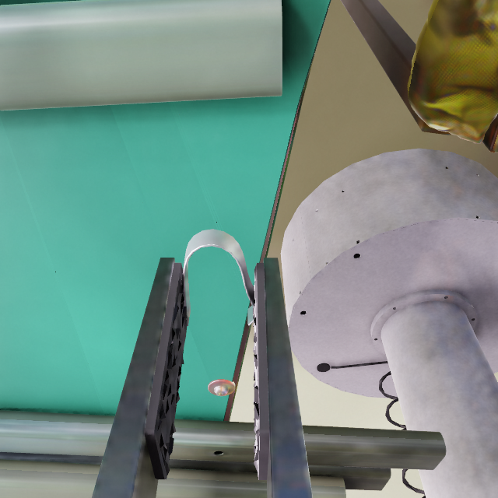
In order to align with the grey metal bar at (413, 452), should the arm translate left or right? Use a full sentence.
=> To grasp the grey metal bar at (413, 452), the jaws have to slide right.
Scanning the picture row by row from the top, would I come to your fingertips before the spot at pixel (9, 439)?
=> Yes.
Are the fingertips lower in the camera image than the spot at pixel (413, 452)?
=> No.
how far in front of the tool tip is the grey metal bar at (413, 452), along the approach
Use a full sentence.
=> Projected onto the approach axis, the distance from the fingertips to the grey metal bar at (413, 452) comes to 3.7 cm.
